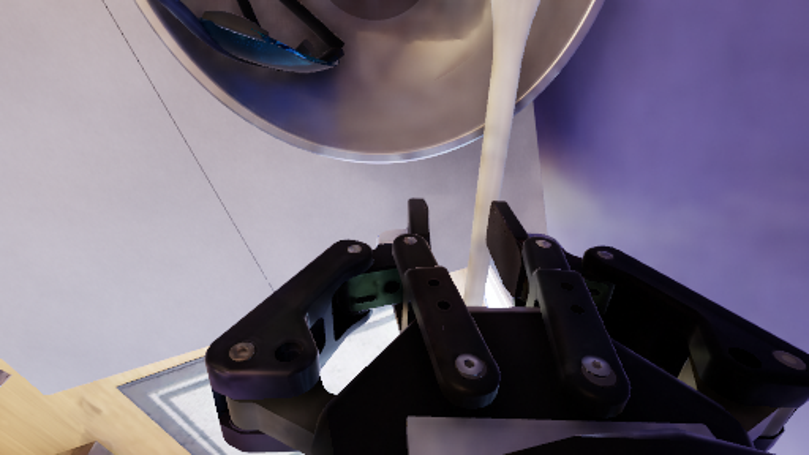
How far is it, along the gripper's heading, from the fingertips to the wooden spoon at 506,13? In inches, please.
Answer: 0.6 inches
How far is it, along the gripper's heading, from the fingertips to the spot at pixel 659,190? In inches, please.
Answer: 1.2 inches
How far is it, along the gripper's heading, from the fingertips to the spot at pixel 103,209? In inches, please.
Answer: 3.0 inches
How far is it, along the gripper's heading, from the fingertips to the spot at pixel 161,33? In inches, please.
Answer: 0.4 inches
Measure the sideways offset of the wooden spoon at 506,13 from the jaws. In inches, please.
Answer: 0.7 inches right
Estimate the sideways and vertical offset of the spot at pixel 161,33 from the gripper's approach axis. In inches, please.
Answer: 4.6 inches left; 2.9 inches up
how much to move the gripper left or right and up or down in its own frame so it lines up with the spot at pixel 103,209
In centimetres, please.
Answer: 22.3 centimetres left; 3.1 centimetres down
